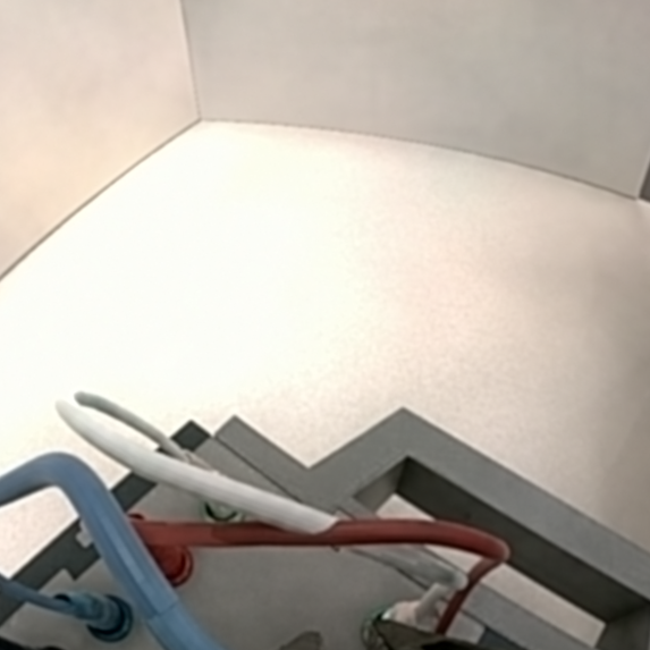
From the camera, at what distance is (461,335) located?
0.980 ft

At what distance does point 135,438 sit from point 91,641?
15.3cm

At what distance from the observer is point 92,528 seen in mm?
25

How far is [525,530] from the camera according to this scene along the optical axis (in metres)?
0.119

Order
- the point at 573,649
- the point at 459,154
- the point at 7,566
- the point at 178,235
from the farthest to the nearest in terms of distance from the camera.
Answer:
the point at 459,154 → the point at 178,235 → the point at 7,566 → the point at 573,649

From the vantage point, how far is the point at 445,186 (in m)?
0.456

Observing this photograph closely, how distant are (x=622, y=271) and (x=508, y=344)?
0.586ft

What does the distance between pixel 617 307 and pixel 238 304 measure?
29.9 cm

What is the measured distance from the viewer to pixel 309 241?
37.3cm

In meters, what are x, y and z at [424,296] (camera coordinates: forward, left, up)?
(0.326, -0.071, 0.021)

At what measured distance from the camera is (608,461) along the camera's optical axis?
0.748 ft

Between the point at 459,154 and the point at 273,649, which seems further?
the point at 459,154

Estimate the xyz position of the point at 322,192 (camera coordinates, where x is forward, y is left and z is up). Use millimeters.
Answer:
(436, 1, 128)

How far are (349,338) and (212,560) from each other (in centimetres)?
19.7

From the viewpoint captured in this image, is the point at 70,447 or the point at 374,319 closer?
the point at 70,447

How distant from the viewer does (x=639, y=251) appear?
1.295ft

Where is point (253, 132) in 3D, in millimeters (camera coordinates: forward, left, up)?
(561, 90, 251)

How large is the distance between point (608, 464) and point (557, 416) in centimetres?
4.3

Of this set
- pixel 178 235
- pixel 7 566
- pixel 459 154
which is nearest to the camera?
pixel 7 566

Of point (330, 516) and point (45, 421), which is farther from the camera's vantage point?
point (45, 421)

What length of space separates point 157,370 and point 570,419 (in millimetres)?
254

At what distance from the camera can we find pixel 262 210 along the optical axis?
0.409m

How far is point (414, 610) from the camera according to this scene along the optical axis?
0.238ft
